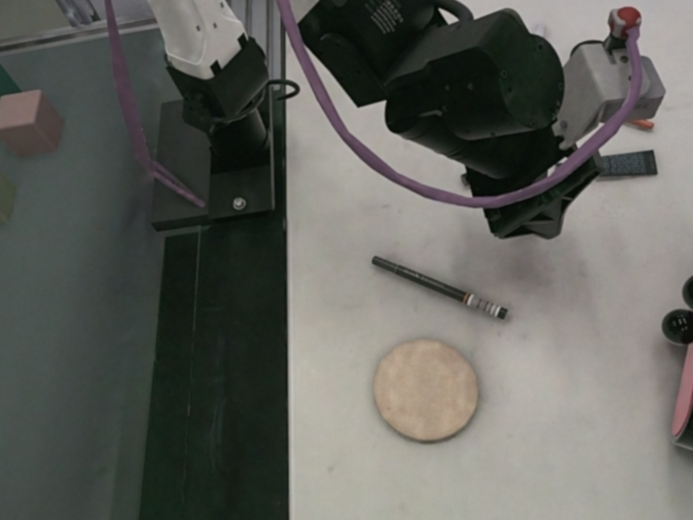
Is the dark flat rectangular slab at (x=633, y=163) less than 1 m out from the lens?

yes

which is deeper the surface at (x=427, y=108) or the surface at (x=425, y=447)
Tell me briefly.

Looks like the surface at (x=425, y=447).

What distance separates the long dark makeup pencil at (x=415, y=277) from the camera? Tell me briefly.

Depth: 0.642 m.

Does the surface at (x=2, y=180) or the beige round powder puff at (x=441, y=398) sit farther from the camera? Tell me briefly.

Probably the surface at (x=2, y=180).

